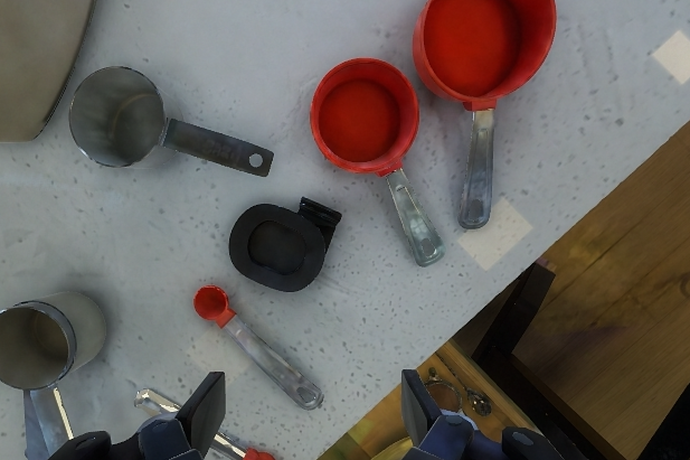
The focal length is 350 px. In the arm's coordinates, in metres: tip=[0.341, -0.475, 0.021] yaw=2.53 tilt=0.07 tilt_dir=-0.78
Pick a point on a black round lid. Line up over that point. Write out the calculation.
Black round lid: at (292, 263)
Going straight down, the gripper lands at: (328, 327)
Offset right in the image: about -0.023 m
Offset up in the image: about 0.047 m
Image right, in the arm's axes = (cos(yaw), sin(yaw)) = (cos(2.53), sin(2.53)) = (-0.819, 0.574)
Image up, in the arm's axes = (-sin(yaw), cos(yaw)) = (-0.574, -0.819)
Move = offset right * image right + offset up * image up = -0.023 * (-0.819, 0.574) + 0.047 * (-0.574, -0.819) = (-0.008, -0.052) m
Goal = tip + move = (0.341, -0.475) + (-0.008, -0.052) = (0.333, -0.527) m
Length of the move = sqrt((-0.008)^2 + (-0.052)^2) = 0.053 m
Lined up to begin with (within 0.02 m)? 0.053 >= 0.02, so no
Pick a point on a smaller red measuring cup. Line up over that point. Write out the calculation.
Smaller red measuring cup: at (378, 125)
Going straight down, the gripper lands at: (328, 327)
Offset right in the image: about 0.034 m
Offset up in the image: about 0.138 m
Image right, in the arm's axes = (cos(yaw), sin(yaw)) = (cos(2.53), sin(2.53)) = (-0.819, 0.574)
Image up, in the arm's axes = (-sin(yaw), cos(yaw)) = (-0.574, -0.819)
Move = offset right * image right + offset up * image up = 0.034 * (-0.819, 0.574) + 0.138 * (-0.574, -0.819) = (-0.107, -0.094) m
Goal = tip + move = (0.341, -0.475) + (-0.107, -0.094) = (0.234, -0.569) m
Length of the move = sqrt((-0.107)^2 + (-0.094)^2) = 0.142 m
Lined up to begin with (within 0.02 m)? 0.142 >= 0.02, so no
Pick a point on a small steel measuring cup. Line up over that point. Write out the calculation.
Small steel measuring cup: at (88, 344)
Going straight down, the gripper lands at: (328, 327)
Offset right in the image: about -0.159 m
Offset up in the image: about -0.008 m
Image right, in the arm's axes = (cos(yaw), sin(yaw)) = (cos(2.53), sin(2.53)) = (-0.819, 0.574)
Image up, in the arm's axes = (-sin(yaw), cos(yaw)) = (-0.574, -0.819)
Move = offset right * image right + offset up * image up = -0.159 * (-0.819, 0.574) + (-0.008) * (-0.574, -0.819) = (0.135, -0.085) m
Goal = tip + move = (0.341, -0.475) + (0.135, -0.085) = (0.476, -0.560) m
Length of the move = sqrt(0.135^2 + (-0.085)^2) = 0.160 m
Lined up to begin with (within 0.02 m)? 0.160 >= 0.02, so no
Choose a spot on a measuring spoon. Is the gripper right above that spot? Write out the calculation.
Measuring spoon: at (207, 302)
Going straight down, the gripper lands at: (328, 327)
Offset right in the image: about -0.085 m
Offset up in the image: about 0.017 m
Image right, in the arm's axes = (cos(yaw), sin(yaw)) = (cos(2.53), sin(2.53)) = (-0.819, 0.574)
Image up, in the arm's axes = (-sin(yaw), cos(yaw)) = (-0.574, -0.819)
Move = offset right * image right + offset up * image up = -0.085 * (-0.819, 0.574) + 0.017 * (-0.574, -0.819) = (0.060, -0.063) m
Goal = tip + move = (0.341, -0.475) + (0.060, -0.063) = (0.401, -0.538) m
Length of the move = sqrt(0.060^2 + (-0.063)^2) = 0.087 m
Lined up (within 0.02 m)? 0.087 >= 0.02, so no
